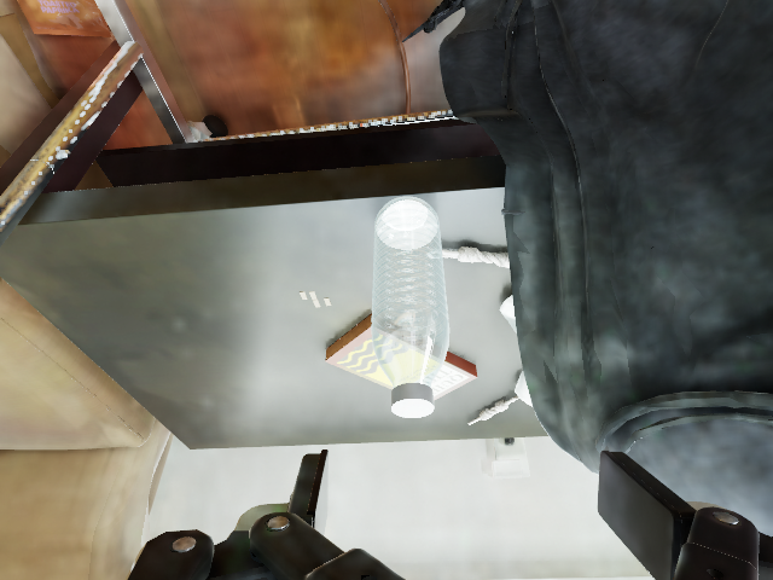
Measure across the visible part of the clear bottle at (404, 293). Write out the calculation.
Real size ≈ 5.8 cm
Edge pixels: (372, 293), (445, 293)
Size in the image = 445 − 372 = 73 px
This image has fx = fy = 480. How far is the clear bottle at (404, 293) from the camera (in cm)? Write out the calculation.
Depth = focal length × real size ÷ size in the image = 480 × 5.8 ÷ 73 = 38.1 cm
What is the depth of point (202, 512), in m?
1.226
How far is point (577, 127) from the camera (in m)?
0.412
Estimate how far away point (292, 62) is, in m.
0.797
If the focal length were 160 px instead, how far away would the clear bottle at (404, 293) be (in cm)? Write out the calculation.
Depth = focal length × real size ÷ size in the image = 160 × 5.8 ÷ 73 = 12.7 cm
